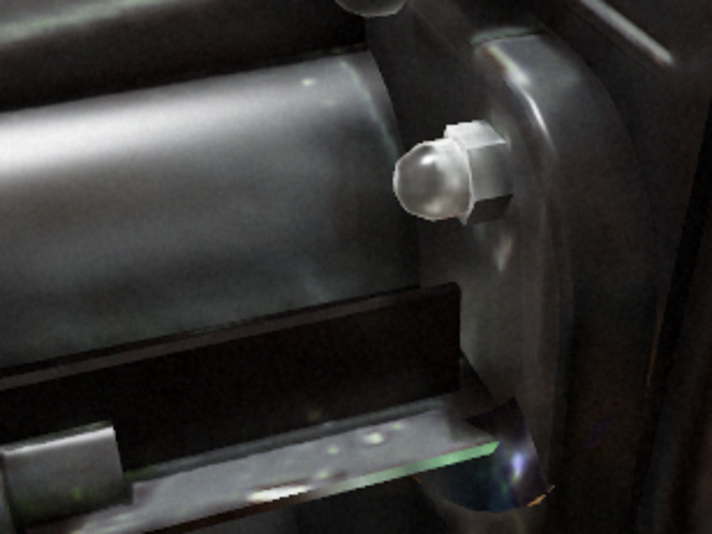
the spot at pixel (636, 294) distance from viewpoint	4.9 inches
the spot at pixel (153, 86) distance to camera	6.5 inches
viewer distance to the spot at pixel (125, 445)	5.5 inches
